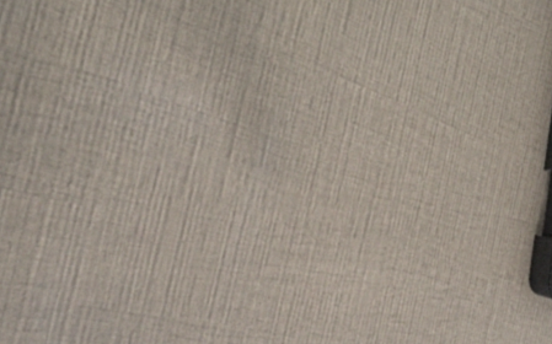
- Given the surface at <530, 52> and the surface at <44, 204>, return the one farther from the camera.
[a] the surface at <530, 52> [b] the surface at <44, 204>
- [a]
- What's the z-distance of the surface at <363, 283> from the camera?
[a] 0.09 m [b] 0.18 m
- [b]
- I'd like the distance from the camera to the surface at <110, 328>.
[a] 0.23 m [b] 0.09 m [c] 0.06 m [d] 0.15 m
- [d]
- Which object has the greater depth, the surface at <477, 0> or the surface at <234, 31>?
[a] the surface at <234, 31> [b] the surface at <477, 0>
- [b]
- How distant is the surface at <216, 261> from the surface at <363, 283>?
[a] 0.05 m [b] 0.09 m [c] 0.03 m
- [a]
- Estimate the camera's range to the surface at <216, 261>.
[a] 0.08 m [b] 0.16 m
- [b]
- What is the direct line distance between the surface at <234, 31> and the surface at <530, 52>?
[a] 0.50 m [b] 0.25 m [c] 0.06 m [d] 0.12 m
- [d]
